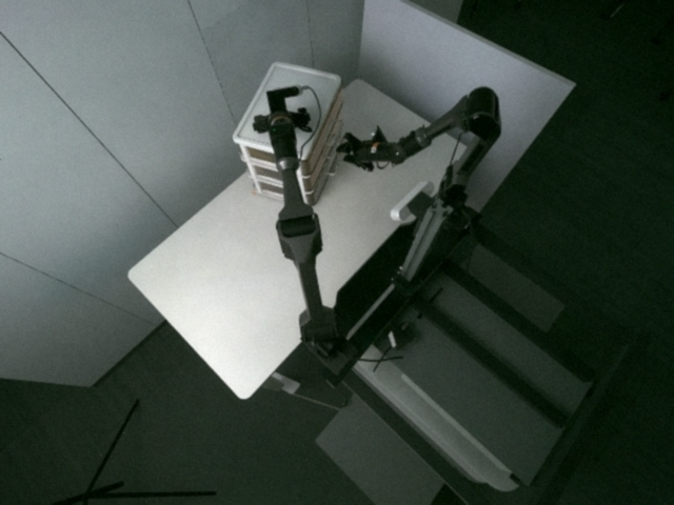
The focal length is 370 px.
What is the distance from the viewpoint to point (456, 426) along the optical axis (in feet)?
3.868

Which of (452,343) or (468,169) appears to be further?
(452,343)

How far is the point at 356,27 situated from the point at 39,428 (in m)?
2.314

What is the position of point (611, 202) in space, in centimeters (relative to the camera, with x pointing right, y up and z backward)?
(160.4, 29.2, -215.5)

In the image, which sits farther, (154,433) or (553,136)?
(553,136)

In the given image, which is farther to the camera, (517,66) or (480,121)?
(517,66)

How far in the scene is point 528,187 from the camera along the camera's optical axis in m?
2.205

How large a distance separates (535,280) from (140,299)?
61.72 inches

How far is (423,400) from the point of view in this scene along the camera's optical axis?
1.244 meters

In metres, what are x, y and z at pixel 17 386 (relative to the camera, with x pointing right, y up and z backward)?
(-1.575, -0.662, -1.816)

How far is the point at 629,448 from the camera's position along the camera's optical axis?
1.661 m

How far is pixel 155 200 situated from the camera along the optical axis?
1.315 meters

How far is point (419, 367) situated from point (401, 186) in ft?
2.074

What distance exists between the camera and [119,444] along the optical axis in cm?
170.7

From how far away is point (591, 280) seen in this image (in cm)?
197.2

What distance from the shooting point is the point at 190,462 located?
5.489 ft

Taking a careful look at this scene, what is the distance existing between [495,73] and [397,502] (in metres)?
1.527

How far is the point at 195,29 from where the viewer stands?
39.93 inches

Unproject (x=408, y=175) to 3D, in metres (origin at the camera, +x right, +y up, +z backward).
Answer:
(0.263, 0.287, -1.365)

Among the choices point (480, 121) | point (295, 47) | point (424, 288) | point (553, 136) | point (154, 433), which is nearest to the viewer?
point (480, 121)

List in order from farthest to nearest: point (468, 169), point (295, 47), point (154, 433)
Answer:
point (154, 433) > point (295, 47) > point (468, 169)

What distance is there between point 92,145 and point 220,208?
42.5cm

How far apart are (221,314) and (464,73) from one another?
1.191 meters
